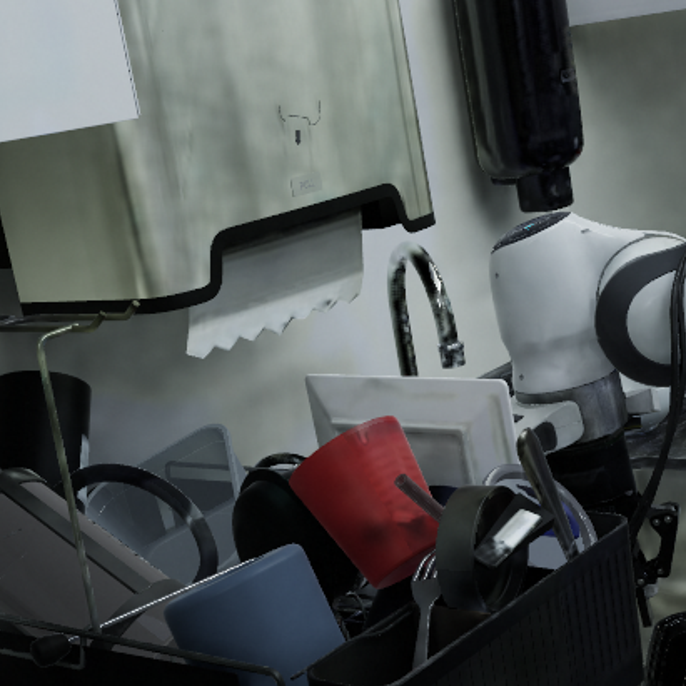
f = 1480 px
Q1. how far is it pixel column 461, row 92 to pixel column 441, row 341
A. 0.429 metres B. 0.886 metres C. 1.829 metres D. 3.776 metres
A1. A.

Q2. does pixel column 246, row 52 exceed 2 metres in distance from the camera
A. Yes B. No
A2. B.

Q3. How far apart are pixel column 246, row 52 and pixel column 556, row 307 in real space, point to point?
A. 0.311 metres B. 0.142 metres
A3. A.

Q4. I'm trying to tell which is farther from the camera, pixel column 441, row 341 or pixel column 142, row 671.
A. pixel column 142, row 671 B. pixel column 441, row 341
A4. B.

